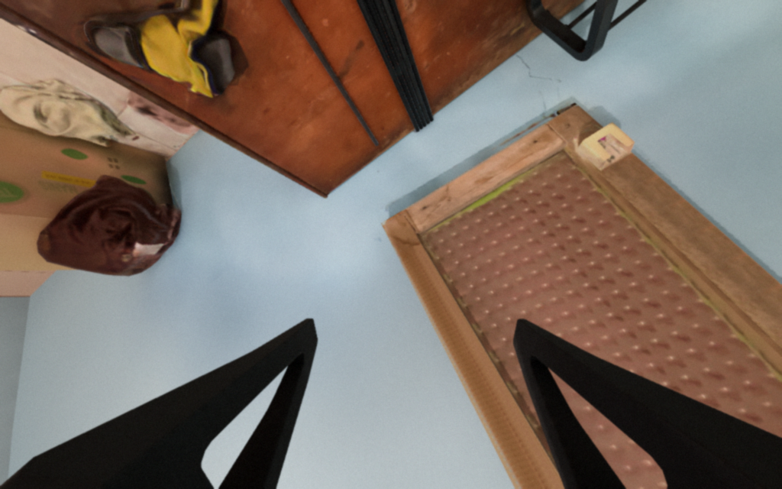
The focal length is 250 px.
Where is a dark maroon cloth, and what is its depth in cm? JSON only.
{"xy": [117, 246], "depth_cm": 88.9}
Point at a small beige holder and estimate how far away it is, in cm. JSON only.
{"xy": [599, 150], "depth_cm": 46.4}
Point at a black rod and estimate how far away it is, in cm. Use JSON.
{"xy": [318, 51], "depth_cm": 42.6}
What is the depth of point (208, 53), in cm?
34.0
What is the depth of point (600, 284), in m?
0.462
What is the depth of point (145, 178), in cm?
108.3
